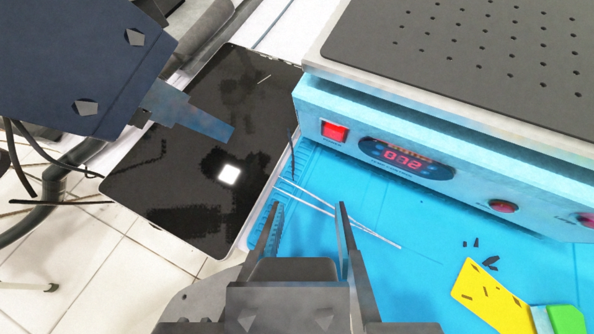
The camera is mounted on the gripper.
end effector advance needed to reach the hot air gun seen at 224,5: 20.1cm
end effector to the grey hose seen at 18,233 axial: 6.8cm
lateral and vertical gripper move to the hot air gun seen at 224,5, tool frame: Left 12.7cm, up 19.7cm
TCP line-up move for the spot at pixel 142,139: Left 20.0cm, up 2.9cm
